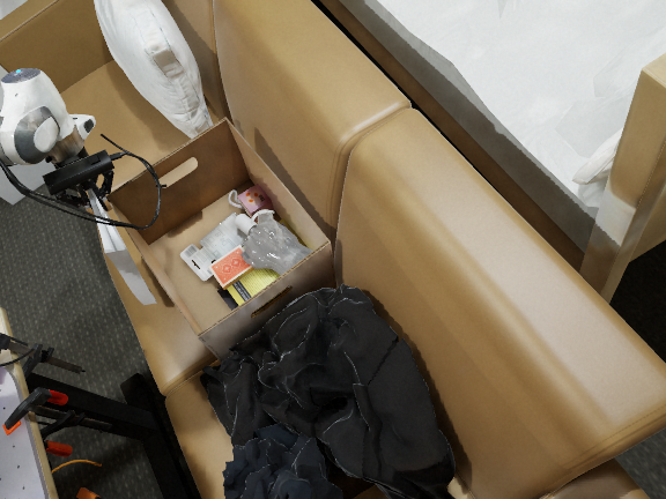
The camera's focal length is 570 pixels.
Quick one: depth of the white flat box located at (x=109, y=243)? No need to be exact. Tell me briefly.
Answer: 1.2 m from the camera.
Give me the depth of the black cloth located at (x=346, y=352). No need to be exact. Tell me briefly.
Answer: Looks like 1.0 m.
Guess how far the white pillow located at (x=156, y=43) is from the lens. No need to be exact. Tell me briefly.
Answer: Roughly 1.3 m from the viewpoint.
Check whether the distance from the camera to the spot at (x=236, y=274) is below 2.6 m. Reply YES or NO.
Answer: YES.
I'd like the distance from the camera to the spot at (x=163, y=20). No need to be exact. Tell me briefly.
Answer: 1.4 m or so.
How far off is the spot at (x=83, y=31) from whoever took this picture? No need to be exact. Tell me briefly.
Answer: Looks like 1.8 m.
